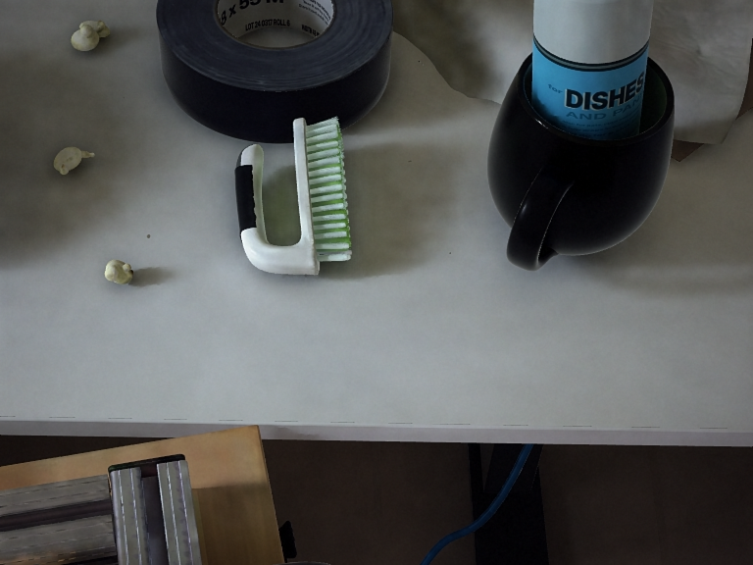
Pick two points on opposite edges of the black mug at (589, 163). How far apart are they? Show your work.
Actual span ~ 10.3 cm
Opposite edges: (487, 160), (668, 167)
Apparent span = sqrt((668 - 487)**2 + (167 - 160)**2) = 181 px
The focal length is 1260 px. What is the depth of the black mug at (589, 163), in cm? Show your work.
Distance = focal length * actual span / apparent span = 1260 * 10.3 / 181 = 71.7 cm
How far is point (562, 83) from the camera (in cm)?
67.6
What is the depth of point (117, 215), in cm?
77.3
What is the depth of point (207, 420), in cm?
68.5
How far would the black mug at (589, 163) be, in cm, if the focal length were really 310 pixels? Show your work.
Distance = focal length * actual span / apparent span = 310 * 10.3 / 181 = 17.6 cm
